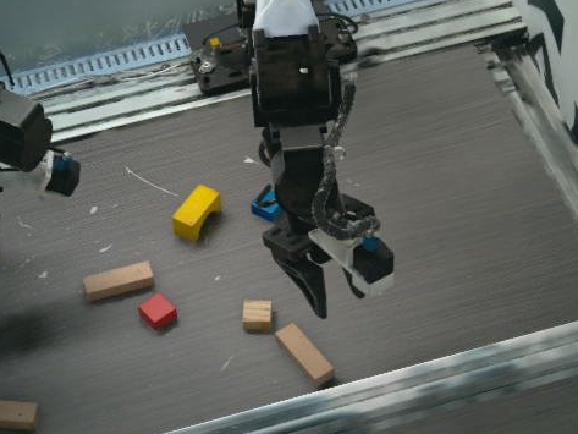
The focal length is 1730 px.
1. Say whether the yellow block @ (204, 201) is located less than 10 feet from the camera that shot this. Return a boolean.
true
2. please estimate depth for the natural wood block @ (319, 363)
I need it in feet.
5.9 feet
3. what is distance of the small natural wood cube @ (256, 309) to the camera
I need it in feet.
6.1 feet
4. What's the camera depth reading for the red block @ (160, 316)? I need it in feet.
6.1 feet
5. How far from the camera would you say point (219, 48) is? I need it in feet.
7.0 feet
